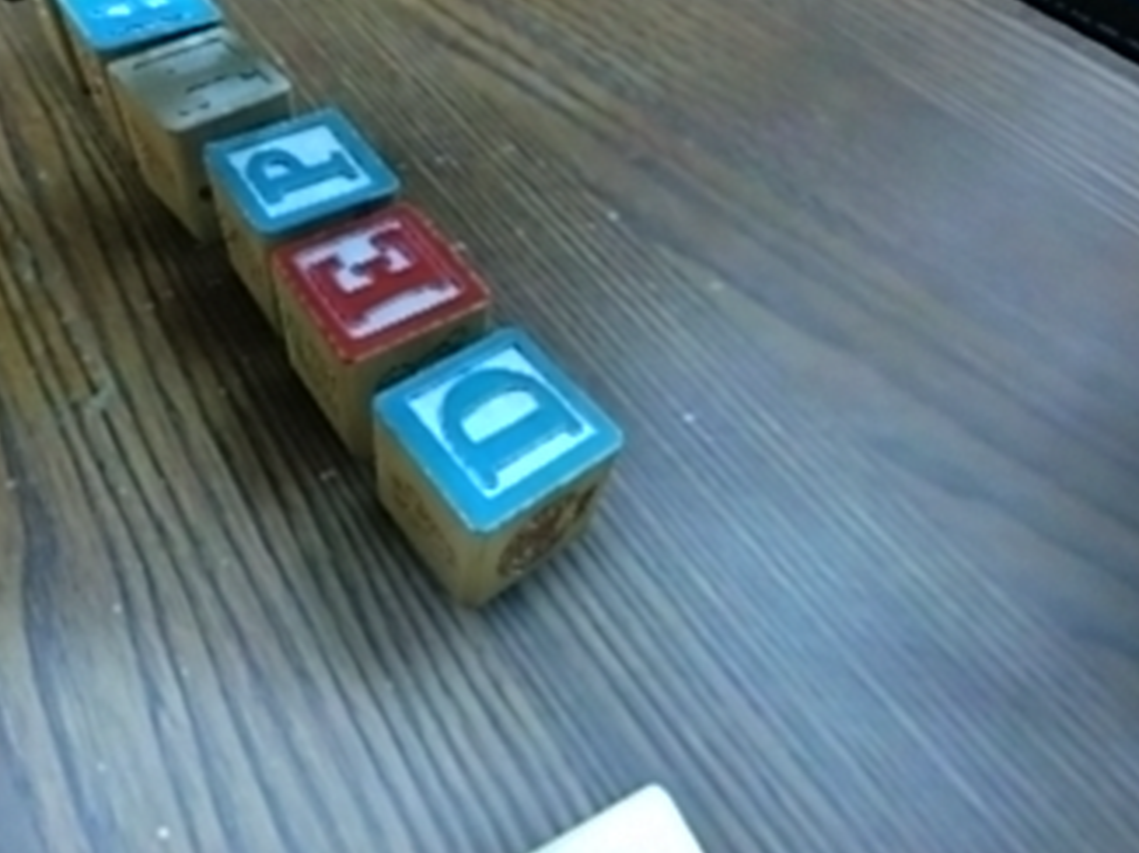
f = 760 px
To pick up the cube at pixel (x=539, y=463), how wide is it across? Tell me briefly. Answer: From the image, the width of the cube at pixel (x=539, y=463) is estimated at 4.0 cm.
